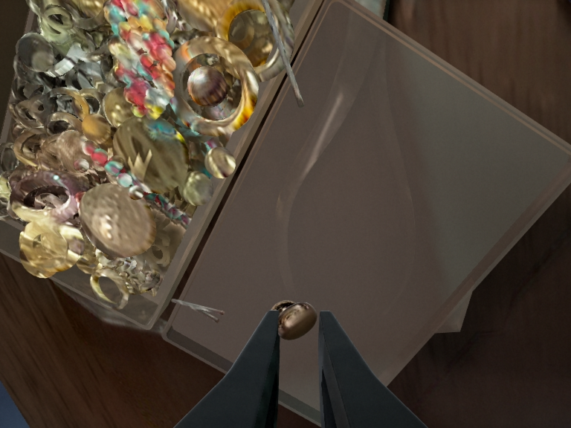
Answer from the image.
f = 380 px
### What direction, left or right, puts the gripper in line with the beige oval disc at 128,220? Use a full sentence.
Measured against the claw, the beige oval disc at 128,220 lies left.

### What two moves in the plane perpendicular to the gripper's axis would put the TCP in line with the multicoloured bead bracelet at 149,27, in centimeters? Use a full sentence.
The sideways and vertical offset from the gripper's axis to the multicoloured bead bracelet at 149,27 is 4.1 centimeters to the left and 7.4 centimeters up.

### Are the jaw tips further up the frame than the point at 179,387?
Yes.

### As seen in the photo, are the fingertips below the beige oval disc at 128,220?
Yes.

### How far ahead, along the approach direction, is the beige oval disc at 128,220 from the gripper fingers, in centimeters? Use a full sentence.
The forward distance from the fingertips along the tool axis to the beige oval disc at 128,220 is 3.1 centimeters.

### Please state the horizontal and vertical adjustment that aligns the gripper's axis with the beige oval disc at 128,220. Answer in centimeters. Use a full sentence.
To center the beige oval disc at 128,220 on the tool axis, the gripper moves 5.8 centimeters to the left and 1.6 centimeters up.

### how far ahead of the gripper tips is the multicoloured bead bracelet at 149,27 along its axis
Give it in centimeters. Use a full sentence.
The fingertips would draw level with the multicoloured bead bracelet at 149,27 after a forward move of 3.3 centimeters.

